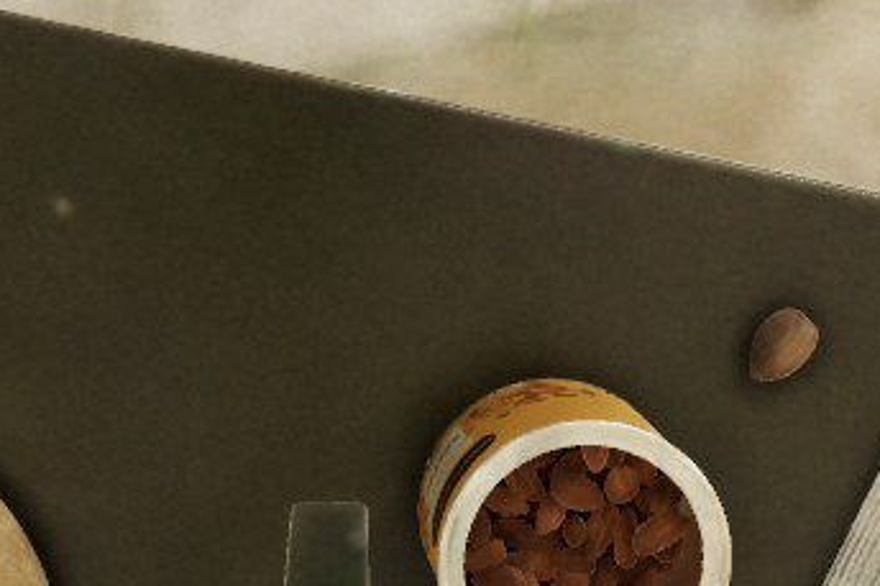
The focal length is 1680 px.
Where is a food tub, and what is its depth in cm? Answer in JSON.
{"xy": [502, 420], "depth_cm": 50.2}
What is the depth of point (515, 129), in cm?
52.2
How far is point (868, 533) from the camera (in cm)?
55.0
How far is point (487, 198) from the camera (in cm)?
52.5
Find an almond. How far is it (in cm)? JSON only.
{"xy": [778, 351], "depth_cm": 53.0}
